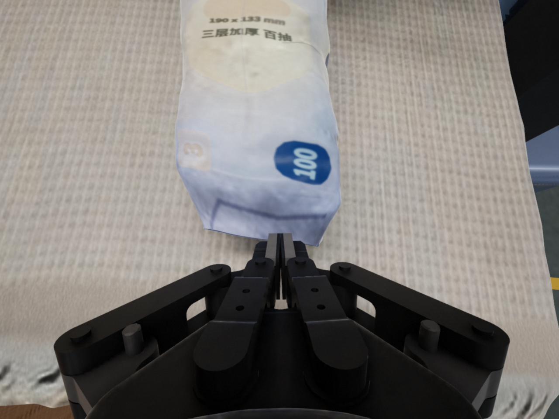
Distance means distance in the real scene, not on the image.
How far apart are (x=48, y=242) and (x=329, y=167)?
0.242 metres

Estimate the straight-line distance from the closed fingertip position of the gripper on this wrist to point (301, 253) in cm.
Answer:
2.1

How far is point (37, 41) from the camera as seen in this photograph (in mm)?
272

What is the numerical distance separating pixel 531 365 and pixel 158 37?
18.03 inches

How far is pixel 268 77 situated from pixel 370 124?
14.9 centimetres

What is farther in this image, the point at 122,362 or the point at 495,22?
the point at 495,22

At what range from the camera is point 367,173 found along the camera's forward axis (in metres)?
0.252

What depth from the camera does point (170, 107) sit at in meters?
0.260

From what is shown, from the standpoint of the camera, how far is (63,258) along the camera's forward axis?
222mm

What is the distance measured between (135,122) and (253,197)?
0.181 meters

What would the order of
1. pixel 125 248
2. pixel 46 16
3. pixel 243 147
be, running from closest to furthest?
1. pixel 243 147
2. pixel 125 248
3. pixel 46 16

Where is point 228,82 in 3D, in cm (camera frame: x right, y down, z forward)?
(-2.9, -7.3, 15.2)

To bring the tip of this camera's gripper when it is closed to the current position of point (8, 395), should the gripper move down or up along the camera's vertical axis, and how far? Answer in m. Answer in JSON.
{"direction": "down", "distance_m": 0.115}

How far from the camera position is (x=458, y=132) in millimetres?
267

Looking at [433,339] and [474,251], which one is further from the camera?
[474,251]

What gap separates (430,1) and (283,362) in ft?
1.334

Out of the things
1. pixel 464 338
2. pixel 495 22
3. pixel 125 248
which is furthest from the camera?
pixel 495 22

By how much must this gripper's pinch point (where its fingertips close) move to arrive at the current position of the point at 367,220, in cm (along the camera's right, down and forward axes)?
(7.9, -1.5, 8.6)

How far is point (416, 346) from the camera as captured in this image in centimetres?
7.8

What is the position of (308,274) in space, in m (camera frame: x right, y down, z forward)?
(0.012, 0.026, 0.106)

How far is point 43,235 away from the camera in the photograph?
0.741 feet

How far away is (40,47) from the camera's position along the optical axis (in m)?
0.271

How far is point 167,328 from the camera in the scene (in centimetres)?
8.9

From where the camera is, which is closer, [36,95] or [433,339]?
[433,339]

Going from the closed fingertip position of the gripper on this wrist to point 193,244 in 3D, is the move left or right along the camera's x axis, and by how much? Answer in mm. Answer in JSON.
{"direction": "left", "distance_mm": 75}

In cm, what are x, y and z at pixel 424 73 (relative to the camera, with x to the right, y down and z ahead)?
(15.4, -14.4, 28.2)
